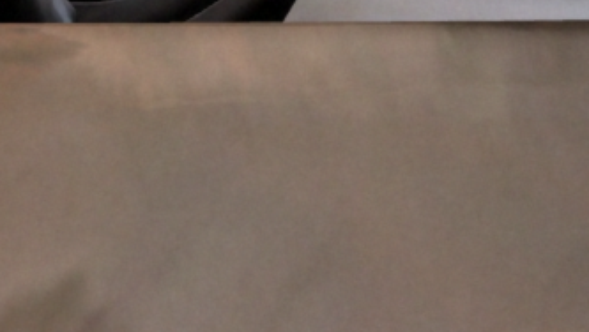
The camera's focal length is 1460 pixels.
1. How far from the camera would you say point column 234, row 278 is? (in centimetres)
Around 20.4 cm.
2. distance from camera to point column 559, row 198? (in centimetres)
Close to 21.7 cm.
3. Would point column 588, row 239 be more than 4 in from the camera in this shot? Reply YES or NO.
YES.
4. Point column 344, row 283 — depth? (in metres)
Close to 0.206 m.
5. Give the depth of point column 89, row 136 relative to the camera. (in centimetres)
I'd estimate 21.3 cm.
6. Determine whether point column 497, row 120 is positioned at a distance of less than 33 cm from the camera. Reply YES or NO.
YES.
